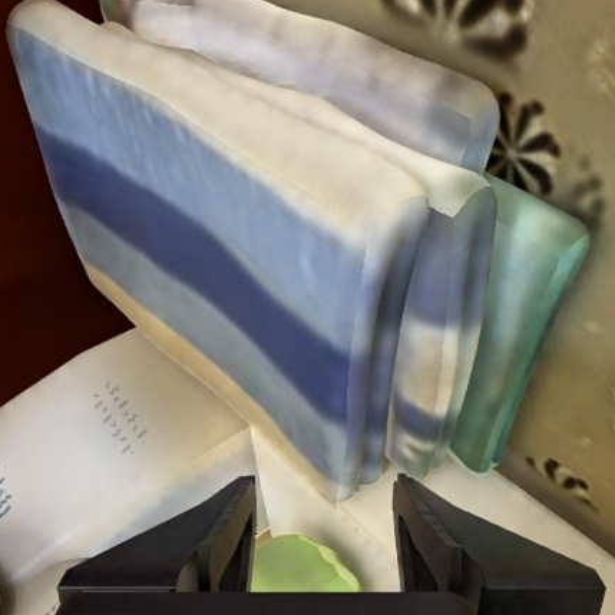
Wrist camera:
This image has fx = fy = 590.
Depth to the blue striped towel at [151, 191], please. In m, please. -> 0.265
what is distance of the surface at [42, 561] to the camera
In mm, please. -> 285
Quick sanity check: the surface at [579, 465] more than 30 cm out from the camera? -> no
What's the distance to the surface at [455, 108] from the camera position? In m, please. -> 0.190
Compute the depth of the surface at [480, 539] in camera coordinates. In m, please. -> 0.113
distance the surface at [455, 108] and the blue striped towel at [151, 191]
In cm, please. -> 13.8
